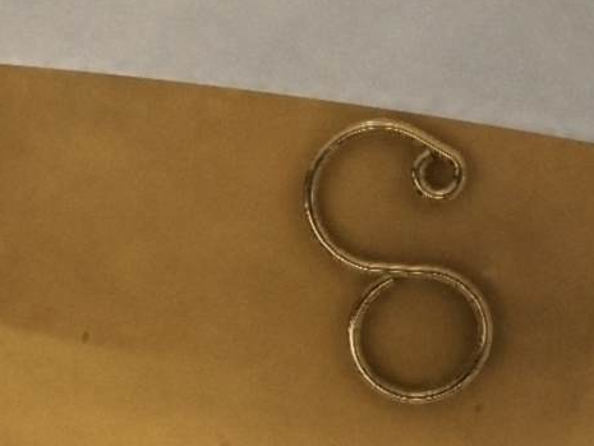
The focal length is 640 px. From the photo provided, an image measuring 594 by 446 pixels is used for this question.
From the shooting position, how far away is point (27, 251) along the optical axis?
161mm

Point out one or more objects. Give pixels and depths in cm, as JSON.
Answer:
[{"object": "curved metal wire", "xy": [479, 357], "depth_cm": 14.9}]

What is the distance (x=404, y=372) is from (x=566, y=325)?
0.140ft

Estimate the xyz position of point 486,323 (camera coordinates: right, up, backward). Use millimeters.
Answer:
(45, -25, -147)

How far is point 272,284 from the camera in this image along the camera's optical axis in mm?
155

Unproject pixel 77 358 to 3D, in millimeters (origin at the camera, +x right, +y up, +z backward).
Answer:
(-60, -36, -163)

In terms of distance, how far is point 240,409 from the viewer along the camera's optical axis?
16.0cm

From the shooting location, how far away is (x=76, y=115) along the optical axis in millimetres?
154

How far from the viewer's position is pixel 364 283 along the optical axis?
6.00 inches

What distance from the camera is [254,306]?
0.156m

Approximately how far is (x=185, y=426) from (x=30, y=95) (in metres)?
0.096

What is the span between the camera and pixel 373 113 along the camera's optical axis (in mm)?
147

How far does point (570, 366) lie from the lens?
150 mm

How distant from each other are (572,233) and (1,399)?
16.2 centimetres

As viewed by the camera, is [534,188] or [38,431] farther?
[38,431]

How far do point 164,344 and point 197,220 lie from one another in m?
0.034
